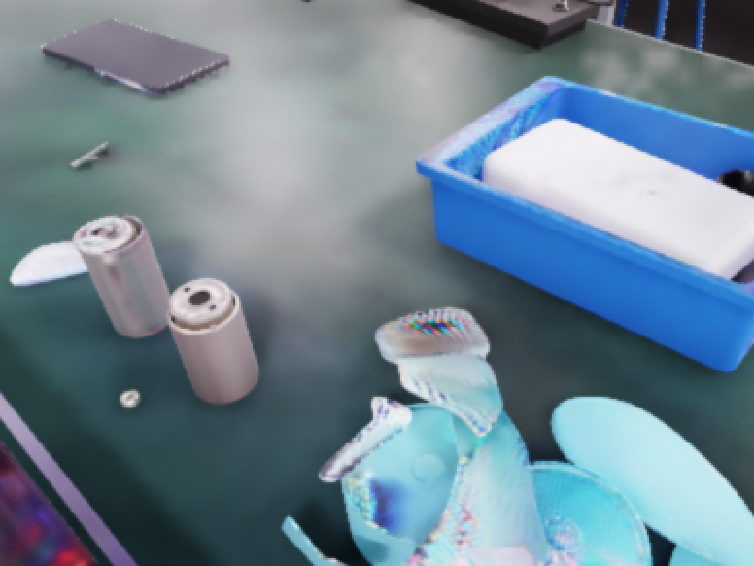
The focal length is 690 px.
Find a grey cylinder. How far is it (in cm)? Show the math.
Position in the image: (210, 347)
Edge pixels: (182, 359), (250, 340)
Apparent size = sqrt((250 - 182)**2 + (359 - 340)**2) = 71 px
Actual size ~ 3.0 cm
Distance = focal length * actual size / apparent size = 690 * 3.0 / 71 = 29.2 cm
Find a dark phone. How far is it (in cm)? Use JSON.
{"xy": [138, 67], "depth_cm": 58.8}
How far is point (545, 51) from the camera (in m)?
0.616
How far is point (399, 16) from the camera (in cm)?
68.3
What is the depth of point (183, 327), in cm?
29.9
